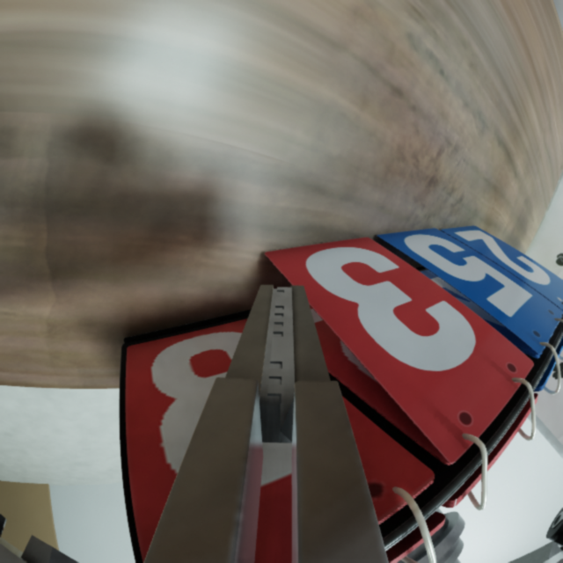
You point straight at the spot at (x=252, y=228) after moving 17mm to the left and 9mm up.
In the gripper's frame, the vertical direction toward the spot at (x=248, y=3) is up.
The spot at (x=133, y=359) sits 99mm from the gripper's fingertips.
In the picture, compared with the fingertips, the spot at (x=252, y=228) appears higher.
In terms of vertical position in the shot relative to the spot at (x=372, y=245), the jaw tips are further down.
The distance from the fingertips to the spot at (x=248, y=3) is 128mm.
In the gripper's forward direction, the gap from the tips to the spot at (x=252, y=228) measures 79mm.
